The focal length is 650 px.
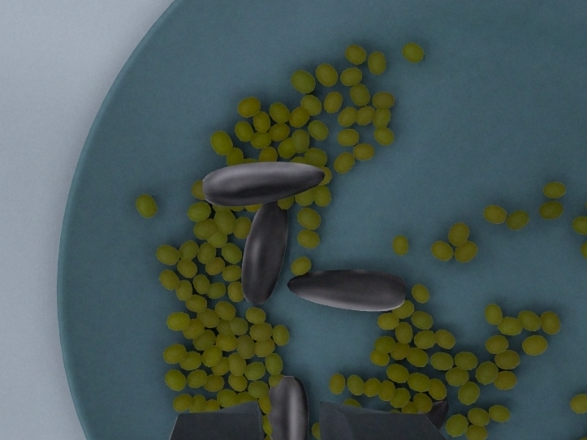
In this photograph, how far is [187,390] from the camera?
0.512 ft

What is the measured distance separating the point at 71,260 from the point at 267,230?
1.74 inches

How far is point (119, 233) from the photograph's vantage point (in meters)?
0.14

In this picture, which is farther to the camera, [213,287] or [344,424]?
[213,287]

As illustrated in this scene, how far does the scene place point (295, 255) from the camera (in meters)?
0.16

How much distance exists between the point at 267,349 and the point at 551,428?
75 millimetres

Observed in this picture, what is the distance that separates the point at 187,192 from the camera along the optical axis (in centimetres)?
14.8

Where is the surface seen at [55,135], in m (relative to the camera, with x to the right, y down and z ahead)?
(-0.058, -0.020, 0.153)

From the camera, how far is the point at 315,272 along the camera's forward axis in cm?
15.5

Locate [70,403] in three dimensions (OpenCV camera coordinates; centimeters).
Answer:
(-5.8, 4.8, 16.5)

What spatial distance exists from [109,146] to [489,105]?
0.09 metres

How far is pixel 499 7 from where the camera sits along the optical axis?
5.77 inches

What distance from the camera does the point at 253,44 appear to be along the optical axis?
13.9cm

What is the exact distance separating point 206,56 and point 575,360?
0.380ft

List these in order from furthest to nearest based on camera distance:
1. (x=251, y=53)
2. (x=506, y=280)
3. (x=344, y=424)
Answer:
(x=506, y=280), (x=251, y=53), (x=344, y=424)

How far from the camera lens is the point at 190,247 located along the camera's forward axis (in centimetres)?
14.8

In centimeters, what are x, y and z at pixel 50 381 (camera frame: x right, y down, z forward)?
(-6.3, 4.2, 16.4)

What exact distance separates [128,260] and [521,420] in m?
0.11

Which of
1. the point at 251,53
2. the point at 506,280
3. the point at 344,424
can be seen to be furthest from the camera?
the point at 506,280

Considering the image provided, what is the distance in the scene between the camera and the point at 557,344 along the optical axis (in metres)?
0.16

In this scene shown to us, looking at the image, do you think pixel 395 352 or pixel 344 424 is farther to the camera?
pixel 395 352

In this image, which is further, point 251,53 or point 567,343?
point 567,343

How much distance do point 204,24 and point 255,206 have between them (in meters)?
0.04
